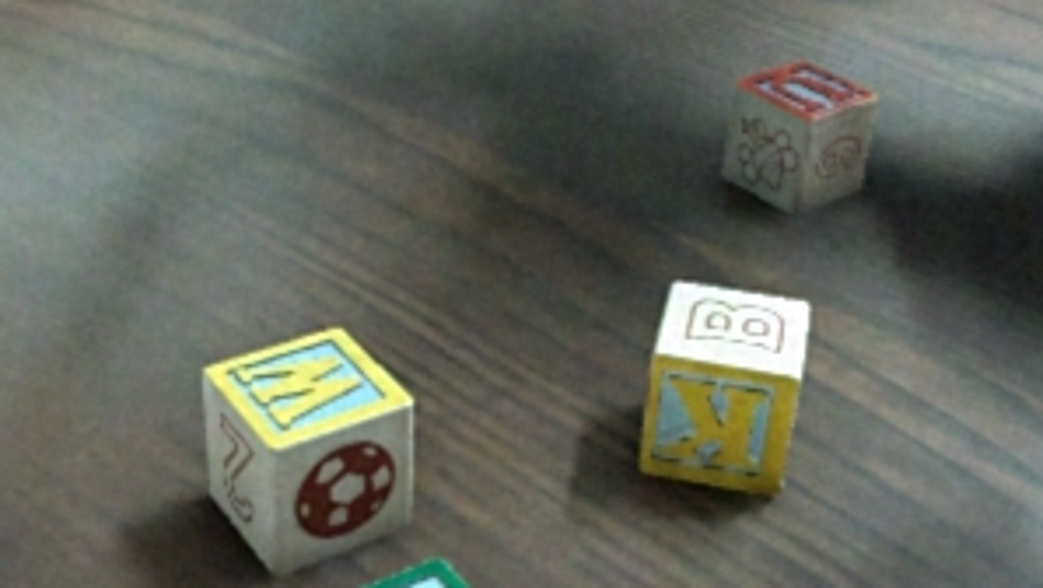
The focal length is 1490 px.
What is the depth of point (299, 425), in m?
0.268
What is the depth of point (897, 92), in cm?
49.8
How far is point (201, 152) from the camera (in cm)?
42.6
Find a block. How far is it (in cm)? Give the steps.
Pixel: (705, 428)
Edge pixels: (707, 482), (739, 291)
Apparent size = √((739 − 707)² + (482 − 291)²) = 194 px
Real size ≈ 4.1 cm
Depth = focal length × real size ÷ apparent size = 1490 × 4.1 ÷ 194 = 31.5 cm
